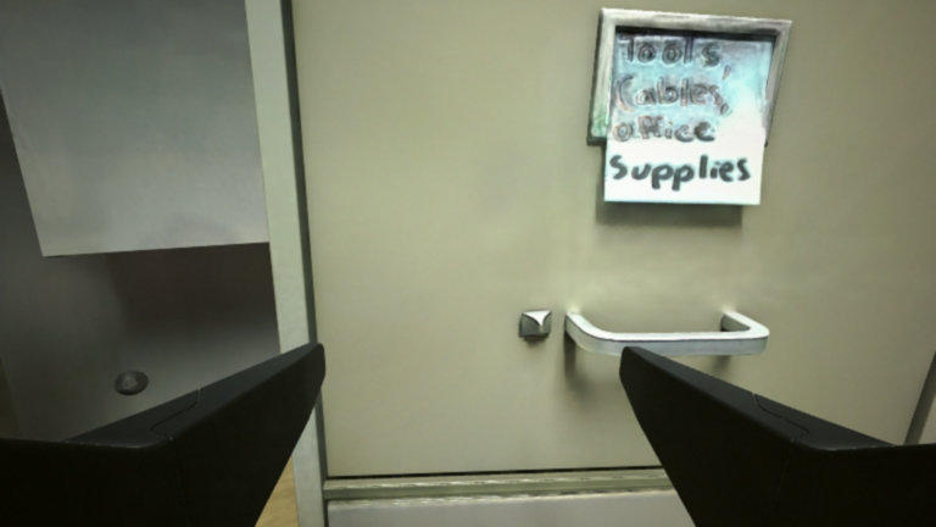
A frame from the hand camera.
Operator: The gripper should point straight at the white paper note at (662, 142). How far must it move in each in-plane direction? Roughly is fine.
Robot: right: 9 cm / up: 7 cm
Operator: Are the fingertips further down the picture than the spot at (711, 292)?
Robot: yes
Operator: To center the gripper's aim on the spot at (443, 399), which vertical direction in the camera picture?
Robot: down
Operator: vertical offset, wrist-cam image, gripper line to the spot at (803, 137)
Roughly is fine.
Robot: up: 7 cm
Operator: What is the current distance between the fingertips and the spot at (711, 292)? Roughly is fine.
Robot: 15 cm
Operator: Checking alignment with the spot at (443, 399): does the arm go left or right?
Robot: left
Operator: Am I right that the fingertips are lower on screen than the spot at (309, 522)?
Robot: no
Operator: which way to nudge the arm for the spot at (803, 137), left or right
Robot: right
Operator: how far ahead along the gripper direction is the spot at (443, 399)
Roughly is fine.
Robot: 7 cm
